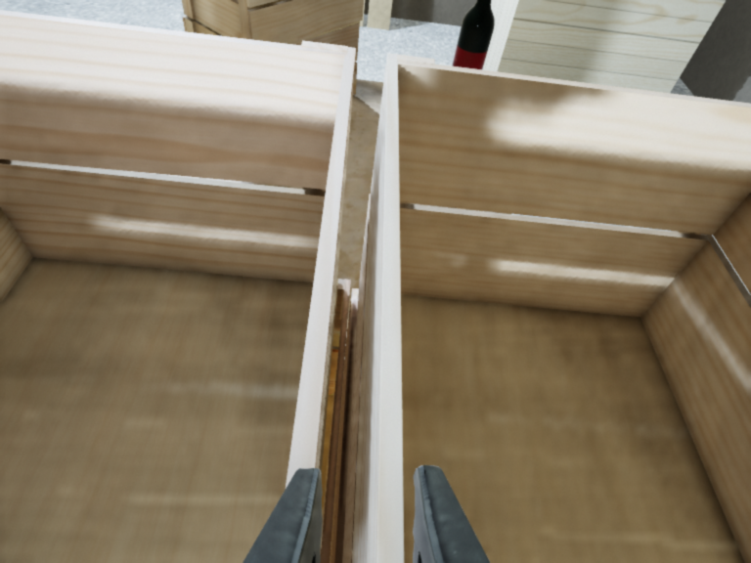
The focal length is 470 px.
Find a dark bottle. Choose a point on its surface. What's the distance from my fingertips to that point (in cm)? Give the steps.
Where the fingertips would meet: pixel (368, 485), depth ~ 9.9 cm
Dark bottle: pixel (467, 45), depth ~ 108.6 cm
Forward = object depth - fingertip depth = 108.6 - 9.9 = 98.7 cm
Right of the fingertips ~ 21.3 cm
Down from the fingertips ~ -58.3 cm
Total distance = sqrt(forward**2 + right**2 + down**2) = sqrt(98.7**2 + 21.3**2 + (-58.3)**2) = 116.6 cm
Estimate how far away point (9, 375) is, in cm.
37.3
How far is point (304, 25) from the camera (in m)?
0.951
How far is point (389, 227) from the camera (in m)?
0.200
